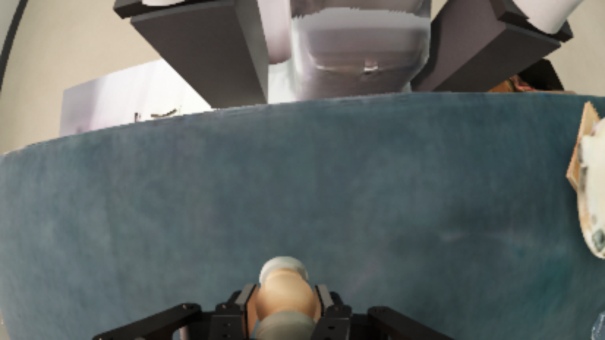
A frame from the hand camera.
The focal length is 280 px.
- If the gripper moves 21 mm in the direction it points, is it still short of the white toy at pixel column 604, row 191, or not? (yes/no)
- Yes
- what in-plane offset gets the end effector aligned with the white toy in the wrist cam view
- Right by 397 mm, up by 52 mm
